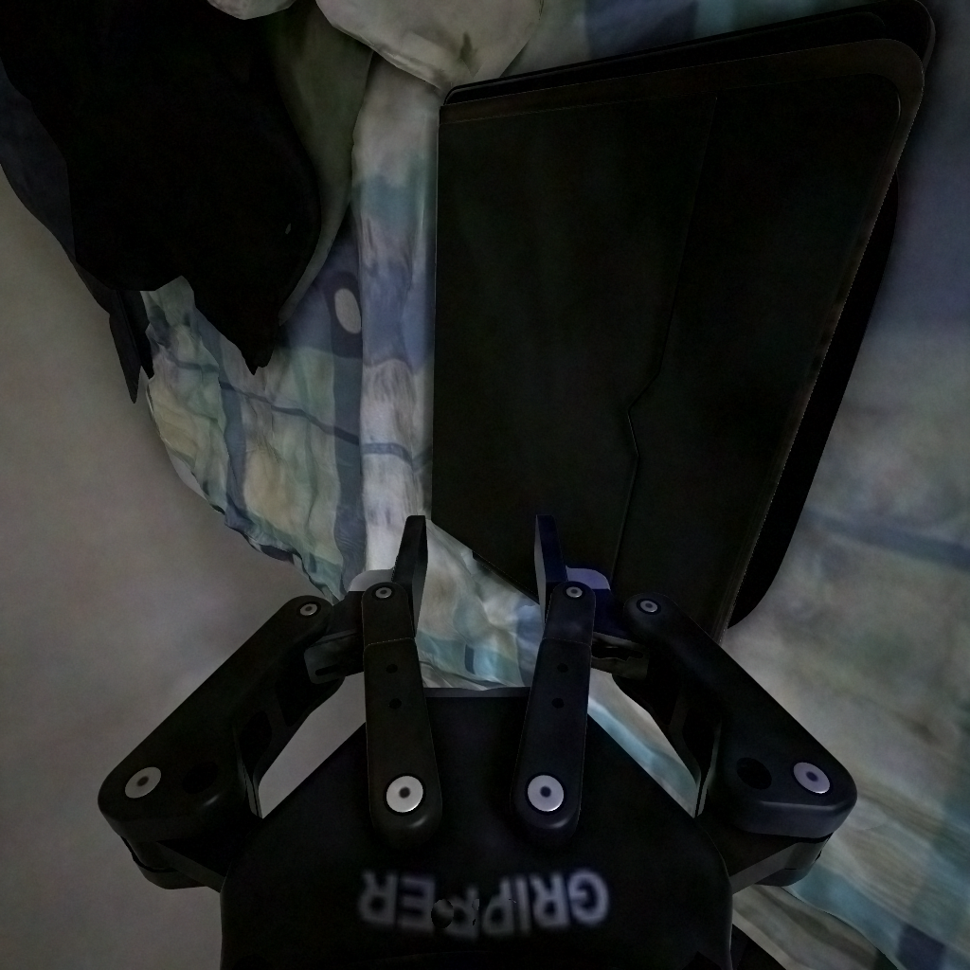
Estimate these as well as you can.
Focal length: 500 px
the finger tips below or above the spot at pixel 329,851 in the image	Above.
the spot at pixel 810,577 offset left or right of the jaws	Right: 5.7 inches.
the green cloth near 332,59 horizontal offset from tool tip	Left: 3.5 inches.
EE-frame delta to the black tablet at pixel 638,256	Right: 2.7 inches, up: 3.4 inches, forward: 3.5 inches.
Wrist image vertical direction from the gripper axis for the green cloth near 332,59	Up.
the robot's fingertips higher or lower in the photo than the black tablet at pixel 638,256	Lower.
